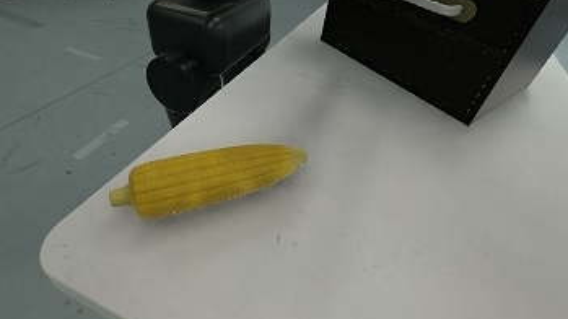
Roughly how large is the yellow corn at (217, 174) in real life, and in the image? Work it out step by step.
Real size ≈ 19.0 cm
Edge pixels: (109, 199), (307, 155)
Size in the image = √((307 − 109)² + (199 − 155)²) = 203 px
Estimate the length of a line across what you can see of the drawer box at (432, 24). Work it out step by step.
Real size ≈ 39.1 cm
Edge pixels: (328, 1), (553, 52)
Size in the image = √((553 − 328)² + (52 − 1)²) = 231 px
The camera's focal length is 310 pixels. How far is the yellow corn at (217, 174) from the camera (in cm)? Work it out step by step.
Depth = focal length × real size / size in the image = 310 × 19.0 / 203 = 29.0 cm
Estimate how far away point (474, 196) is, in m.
0.36
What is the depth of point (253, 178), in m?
0.30
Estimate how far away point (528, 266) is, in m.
0.30
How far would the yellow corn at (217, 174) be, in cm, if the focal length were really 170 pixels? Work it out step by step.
Depth = focal length × real size / size in the image = 170 × 19.0 / 203 = 15.9 cm
